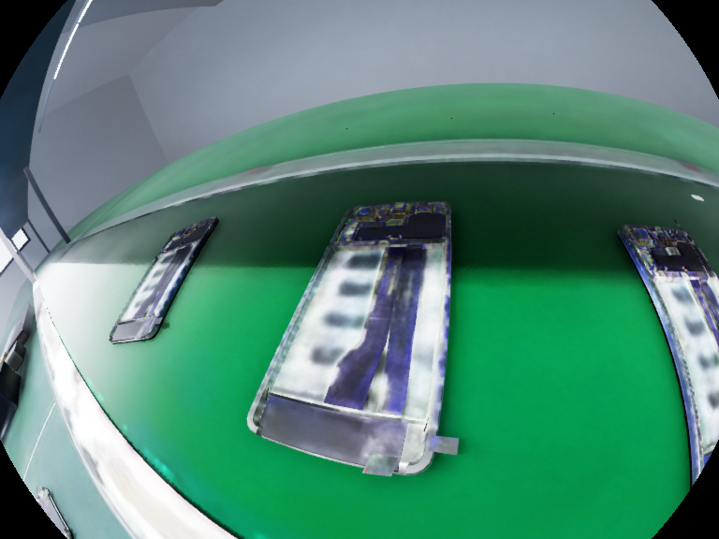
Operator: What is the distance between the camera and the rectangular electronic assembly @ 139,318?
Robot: 171 millimetres
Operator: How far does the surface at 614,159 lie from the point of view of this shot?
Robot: 182 millimetres
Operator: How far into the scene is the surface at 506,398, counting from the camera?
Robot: 85 millimetres
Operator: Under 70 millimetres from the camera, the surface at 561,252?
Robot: no
